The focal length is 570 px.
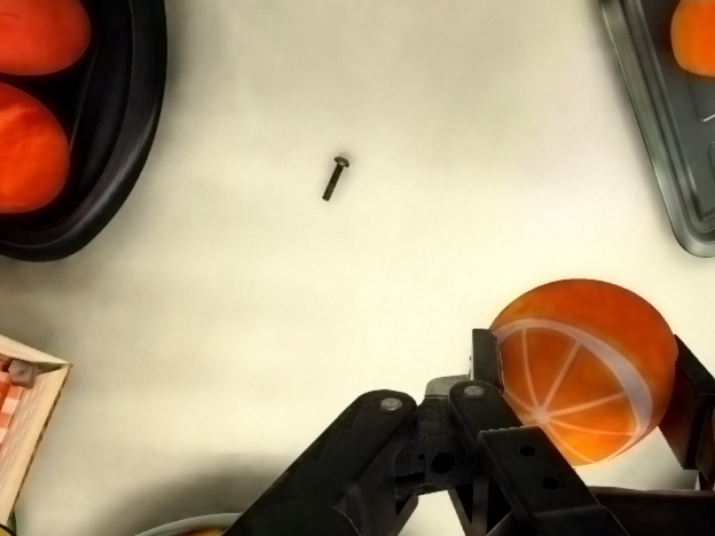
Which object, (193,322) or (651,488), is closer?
(193,322)

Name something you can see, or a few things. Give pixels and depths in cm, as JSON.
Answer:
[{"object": "orange fruit", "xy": [712, 23], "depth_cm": 22.9}, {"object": "red fruit", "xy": [16, 34], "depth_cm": 24.4}]

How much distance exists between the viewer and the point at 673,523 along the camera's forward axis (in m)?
0.079

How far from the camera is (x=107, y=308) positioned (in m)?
0.316

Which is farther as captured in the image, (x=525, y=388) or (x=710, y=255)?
(x=710, y=255)

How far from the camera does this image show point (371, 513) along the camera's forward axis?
10.1 cm

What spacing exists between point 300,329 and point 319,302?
1.8cm

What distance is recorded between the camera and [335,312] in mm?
316

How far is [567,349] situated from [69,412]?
0.963ft

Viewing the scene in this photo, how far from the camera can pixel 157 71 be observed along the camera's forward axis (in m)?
0.259

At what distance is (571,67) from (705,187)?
10.0 centimetres

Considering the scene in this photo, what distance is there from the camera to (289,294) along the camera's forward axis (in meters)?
0.313

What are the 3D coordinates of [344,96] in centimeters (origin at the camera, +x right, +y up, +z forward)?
(-0.5, 8.2, 28.9)

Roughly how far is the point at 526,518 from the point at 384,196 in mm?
235

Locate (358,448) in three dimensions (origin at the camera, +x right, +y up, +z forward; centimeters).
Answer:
(0.0, -3.3, 10.2)

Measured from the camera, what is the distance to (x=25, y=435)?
0.807 ft

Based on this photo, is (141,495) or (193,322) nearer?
(193,322)

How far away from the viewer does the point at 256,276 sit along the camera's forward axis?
0.311 metres
